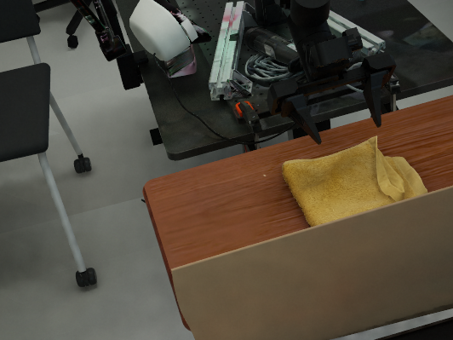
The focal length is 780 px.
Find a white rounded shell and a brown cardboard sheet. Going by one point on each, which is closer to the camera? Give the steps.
White rounded shell: at (177, 32), depth ~ 149.6 cm
Brown cardboard sheet: at (273, 304), depth ~ 101.0 cm
Compare the depths: 101.0 < 149.6
Closer: brown cardboard sheet
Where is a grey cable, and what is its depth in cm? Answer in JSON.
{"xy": [249, 67], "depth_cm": 152.7}
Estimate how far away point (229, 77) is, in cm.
148.3
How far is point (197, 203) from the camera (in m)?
1.22
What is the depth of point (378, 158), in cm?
120.0
